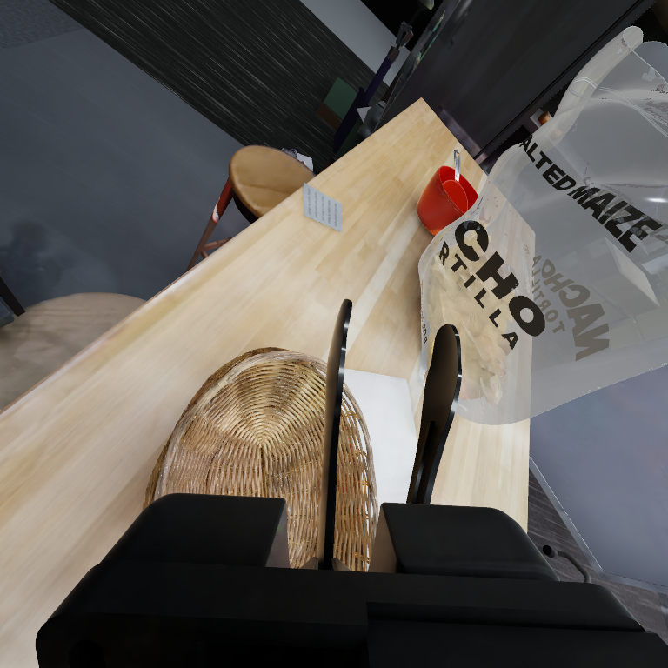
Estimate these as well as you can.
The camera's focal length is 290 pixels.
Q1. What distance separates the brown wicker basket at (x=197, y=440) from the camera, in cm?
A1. 21.8 cm

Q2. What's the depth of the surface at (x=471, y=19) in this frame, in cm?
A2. 88.9 cm

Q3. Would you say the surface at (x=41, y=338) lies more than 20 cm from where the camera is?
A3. yes

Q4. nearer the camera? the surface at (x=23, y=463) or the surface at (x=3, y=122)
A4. the surface at (x=23, y=463)

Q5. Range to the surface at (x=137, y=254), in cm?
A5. 124.3 cm

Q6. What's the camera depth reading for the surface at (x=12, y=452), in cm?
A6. 20.3 cm

